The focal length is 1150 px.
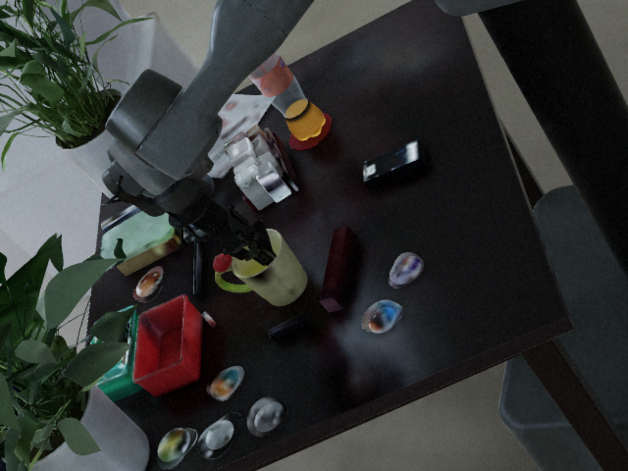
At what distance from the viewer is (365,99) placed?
206.8cm

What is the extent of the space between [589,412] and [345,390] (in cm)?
38.6

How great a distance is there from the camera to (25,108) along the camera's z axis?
2.074m

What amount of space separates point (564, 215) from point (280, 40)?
114.2cm

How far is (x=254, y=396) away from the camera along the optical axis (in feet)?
5.673

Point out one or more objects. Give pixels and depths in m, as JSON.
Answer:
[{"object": "yellow cup", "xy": [291, 278], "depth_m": 1.795}, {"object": "bottle", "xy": [289, 93], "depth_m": 1.996}, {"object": "red box", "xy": [158, 352], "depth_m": 1.909}, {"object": "potted plant", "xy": [68, 400], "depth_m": 1.680}]

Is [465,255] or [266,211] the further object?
[266,211]

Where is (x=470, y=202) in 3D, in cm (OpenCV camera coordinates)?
(23.8, -5.0, 175.4)

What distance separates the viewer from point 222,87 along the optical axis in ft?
4.131

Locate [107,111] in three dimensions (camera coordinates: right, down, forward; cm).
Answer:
(-40.0, -24.0, 223.2)

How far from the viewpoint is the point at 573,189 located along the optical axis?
230.8cm

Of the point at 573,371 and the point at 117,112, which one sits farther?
the point at 573,371

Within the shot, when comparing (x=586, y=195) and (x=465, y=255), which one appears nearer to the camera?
(x=465, y=255)

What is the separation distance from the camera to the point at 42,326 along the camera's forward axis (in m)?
1.683

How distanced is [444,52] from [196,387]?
732 millimetres

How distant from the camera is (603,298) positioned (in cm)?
209.4

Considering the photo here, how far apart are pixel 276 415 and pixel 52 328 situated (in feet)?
1.154

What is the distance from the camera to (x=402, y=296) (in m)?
1.701
